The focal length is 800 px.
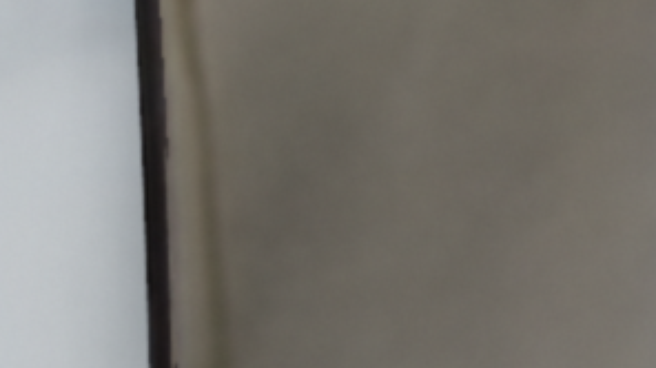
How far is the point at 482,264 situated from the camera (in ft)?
0.63

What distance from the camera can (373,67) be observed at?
192 millimetres

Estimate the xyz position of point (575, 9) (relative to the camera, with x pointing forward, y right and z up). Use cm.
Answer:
(19.0, 5.6, 3.9)

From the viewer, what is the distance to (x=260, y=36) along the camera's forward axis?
194mm

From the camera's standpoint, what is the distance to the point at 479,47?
0.626ft

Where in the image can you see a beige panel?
(588, 78)

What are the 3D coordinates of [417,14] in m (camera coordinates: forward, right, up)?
(0.191, 0.021, 0.039)

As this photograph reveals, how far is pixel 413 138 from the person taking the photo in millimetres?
193

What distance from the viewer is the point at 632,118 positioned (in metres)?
0.19

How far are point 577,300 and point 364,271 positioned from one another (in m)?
0.05

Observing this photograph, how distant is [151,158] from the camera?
0.20m

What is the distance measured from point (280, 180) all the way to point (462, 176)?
0.142ft

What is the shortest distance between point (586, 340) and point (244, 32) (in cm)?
10.9

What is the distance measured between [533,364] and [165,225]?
0.10 m

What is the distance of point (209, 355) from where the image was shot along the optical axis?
197 mm
